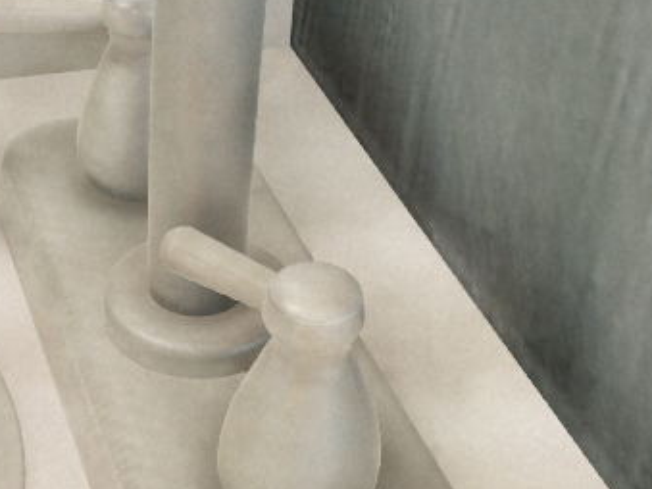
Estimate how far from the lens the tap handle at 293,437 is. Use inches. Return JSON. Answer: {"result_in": 7.9}
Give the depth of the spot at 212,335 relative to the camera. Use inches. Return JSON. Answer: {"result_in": 9.6}
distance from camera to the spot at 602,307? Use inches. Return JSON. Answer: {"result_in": 9.5}
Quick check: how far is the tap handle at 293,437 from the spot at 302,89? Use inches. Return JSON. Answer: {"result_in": 6.8}
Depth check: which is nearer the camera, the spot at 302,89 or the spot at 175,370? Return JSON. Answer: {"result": "spot at 175,370"}
